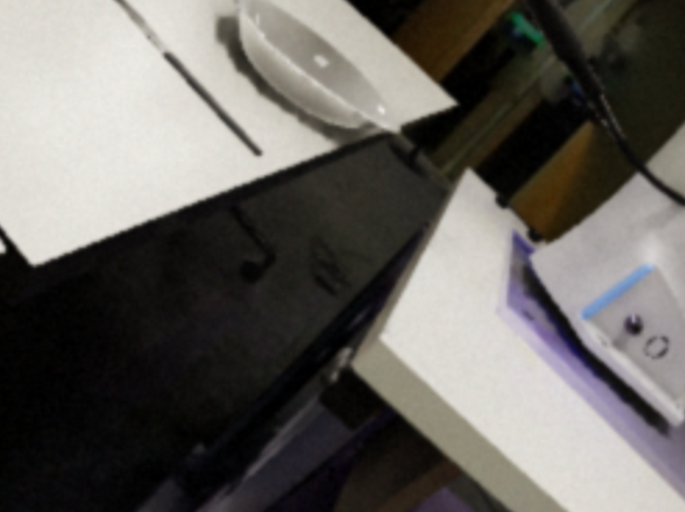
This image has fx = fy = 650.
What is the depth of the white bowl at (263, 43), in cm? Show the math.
Actual span ≈ 17.1 cm
Edges: (239, 15), (383, 130)
Span in pixels = √((383 - 239)² + (130 - 15)²) = 184 px
Depth = focal length × actual span / span in pixels = 650 × 17.1 / 184 = 60.4 cm
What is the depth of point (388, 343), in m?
0.33
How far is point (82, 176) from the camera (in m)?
0.28
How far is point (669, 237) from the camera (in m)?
0.51
